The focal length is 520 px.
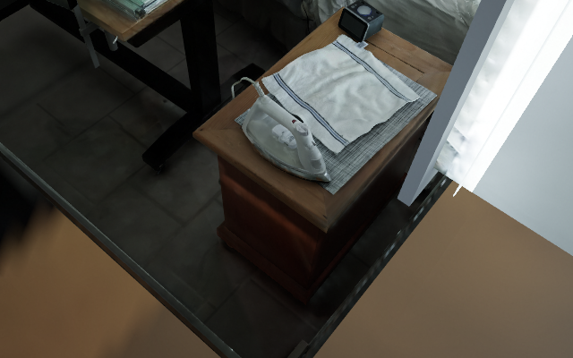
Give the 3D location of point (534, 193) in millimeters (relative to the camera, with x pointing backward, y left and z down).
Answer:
(-999, -474, 28)

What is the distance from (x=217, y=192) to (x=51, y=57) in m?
1.027

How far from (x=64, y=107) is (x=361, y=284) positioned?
1384mm

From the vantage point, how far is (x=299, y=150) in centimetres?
120.0

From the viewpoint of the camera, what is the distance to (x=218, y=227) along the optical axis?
5.728 ft

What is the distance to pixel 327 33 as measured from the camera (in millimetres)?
1527

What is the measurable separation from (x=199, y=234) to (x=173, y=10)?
2.514 feet

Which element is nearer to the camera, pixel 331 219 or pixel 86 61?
pixel 331 219

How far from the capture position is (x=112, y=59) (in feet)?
7.029

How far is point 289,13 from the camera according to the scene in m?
2.052

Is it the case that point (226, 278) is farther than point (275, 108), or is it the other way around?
point (226, 278)

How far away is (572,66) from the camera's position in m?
0.785

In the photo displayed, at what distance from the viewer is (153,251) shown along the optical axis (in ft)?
5.901

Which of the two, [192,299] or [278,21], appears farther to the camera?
[278,21]

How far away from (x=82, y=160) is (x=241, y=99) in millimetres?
918

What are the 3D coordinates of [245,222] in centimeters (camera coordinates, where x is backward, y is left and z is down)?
(-158.6, 12.4, 13.2)

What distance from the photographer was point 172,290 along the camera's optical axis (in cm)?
172.5
